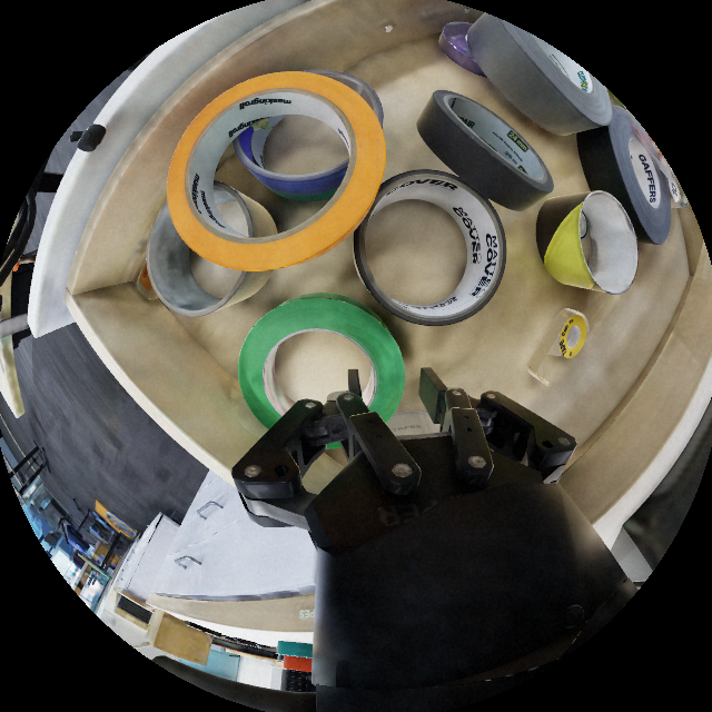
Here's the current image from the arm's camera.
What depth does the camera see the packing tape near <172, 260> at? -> ~13.8 cm.
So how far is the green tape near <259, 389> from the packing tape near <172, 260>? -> ~11.5 cm.
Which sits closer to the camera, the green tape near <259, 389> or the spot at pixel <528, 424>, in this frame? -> The spot at pixel <528, 424>.
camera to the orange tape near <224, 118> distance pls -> ~7.0 cm.
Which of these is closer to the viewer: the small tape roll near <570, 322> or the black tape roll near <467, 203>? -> The black tape roll.
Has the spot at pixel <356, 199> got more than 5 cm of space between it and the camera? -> Yes.
